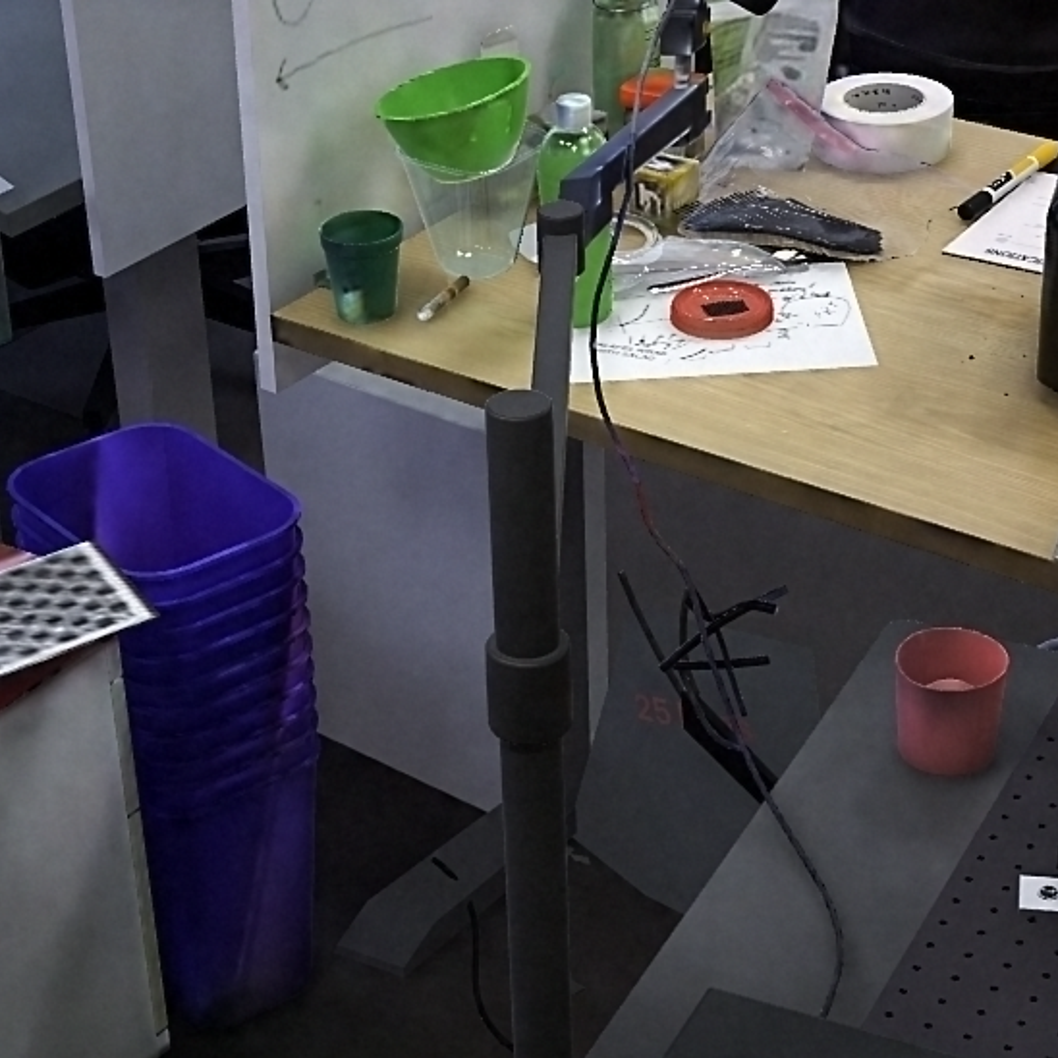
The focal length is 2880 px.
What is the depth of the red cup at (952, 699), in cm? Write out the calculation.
True size ≈ 10.6 cm
Opposite edges: (952, 627), (952, 775)
Size in pixels = 775 − 627 = 148 px
Depth = focal length × true size ÷ size in pixels = 2880 × 10.6 ÷ 148 = 206.3 cm
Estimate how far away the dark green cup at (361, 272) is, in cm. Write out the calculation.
True size ≈ 10.7 cm
Opposite edges: (361, 210), (361, 323)
Size in pixels = 323 − 210 = 113 px
Depth = focal length × true size ÷ size in pixels = 2880 × 10.7 ÷ 113 = 272.7 cm
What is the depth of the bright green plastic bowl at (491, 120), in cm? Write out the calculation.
True size ≈ 14.0 cm
Opposite edges: (374, 113), (527, 113)
Size in pixels = 527 − 374 = 153 px
Depth = focal length × true size ÷ size in pixels = 2880 × 14.0 ÷ 153 = 263.5 cm
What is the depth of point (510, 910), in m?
1.542
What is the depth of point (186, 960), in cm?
292.8
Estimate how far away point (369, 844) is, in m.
3.250
